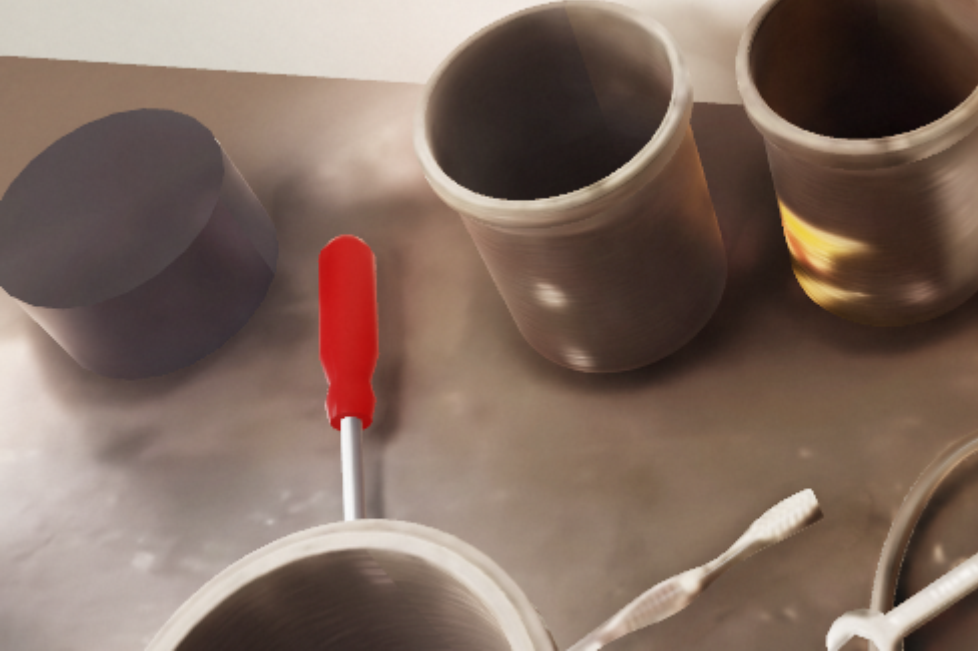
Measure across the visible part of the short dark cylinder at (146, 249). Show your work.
True size ~ 12.9 cm
Edges: (46, 149), (233, 336)
Apparent size = sqrt((233 - 46)**2 + (336 - 149)**2) = 264 px
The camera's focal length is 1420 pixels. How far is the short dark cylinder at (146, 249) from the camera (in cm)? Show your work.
Distance = focal length * true size / apparent size = 1420 * 12.9 / 264 = 69.4 cm
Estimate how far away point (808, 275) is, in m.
0.596
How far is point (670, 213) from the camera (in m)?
0.553
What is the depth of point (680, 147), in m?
0.544
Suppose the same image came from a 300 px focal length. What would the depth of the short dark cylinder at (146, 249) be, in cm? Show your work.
Distance = focal length * true size / apparent size = 300 * 12.9 / 264 = 14.7 cm
